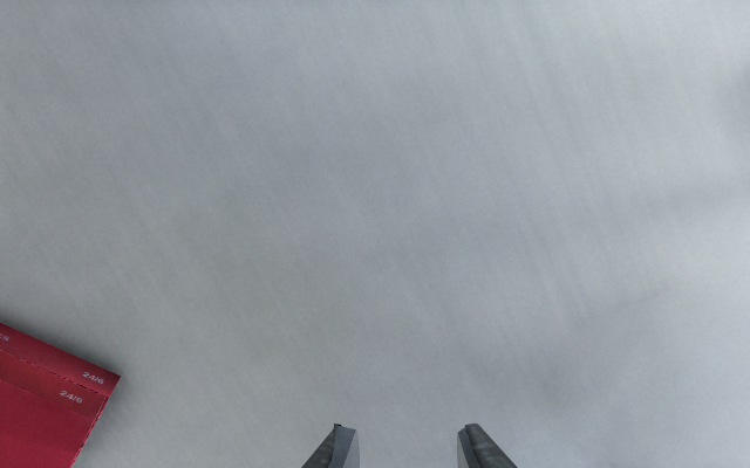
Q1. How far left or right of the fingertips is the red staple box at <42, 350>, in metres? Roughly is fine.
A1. left 0.14

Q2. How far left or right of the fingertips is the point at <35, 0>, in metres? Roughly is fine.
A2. left 0.13

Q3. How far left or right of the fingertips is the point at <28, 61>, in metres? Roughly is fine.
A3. left 0.13

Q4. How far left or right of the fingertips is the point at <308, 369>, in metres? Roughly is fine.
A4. left 0.03

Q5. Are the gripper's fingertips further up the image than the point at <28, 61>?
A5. no

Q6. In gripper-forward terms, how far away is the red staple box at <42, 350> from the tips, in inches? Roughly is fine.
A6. 3

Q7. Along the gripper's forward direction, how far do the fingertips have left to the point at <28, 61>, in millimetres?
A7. 140

